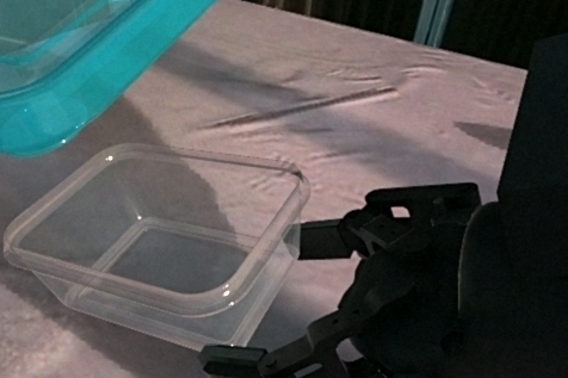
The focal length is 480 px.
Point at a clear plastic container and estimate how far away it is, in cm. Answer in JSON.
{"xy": [152, 229], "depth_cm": 31.3}
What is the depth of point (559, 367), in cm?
14.3
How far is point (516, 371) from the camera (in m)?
0.151
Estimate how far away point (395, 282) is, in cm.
18.6
